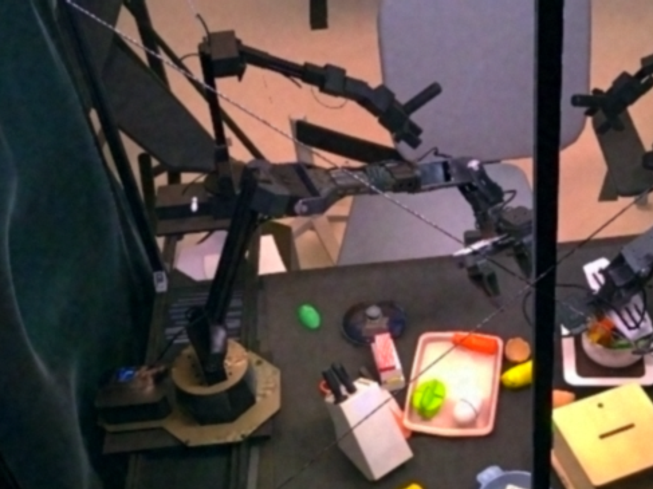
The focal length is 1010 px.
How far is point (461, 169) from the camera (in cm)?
158.1
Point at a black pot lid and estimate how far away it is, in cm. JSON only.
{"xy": [377, 310], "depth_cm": 179.9}
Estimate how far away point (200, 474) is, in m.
1.61
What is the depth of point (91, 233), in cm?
160.5
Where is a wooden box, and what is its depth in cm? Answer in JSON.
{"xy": [608, 440], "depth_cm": 147.3}
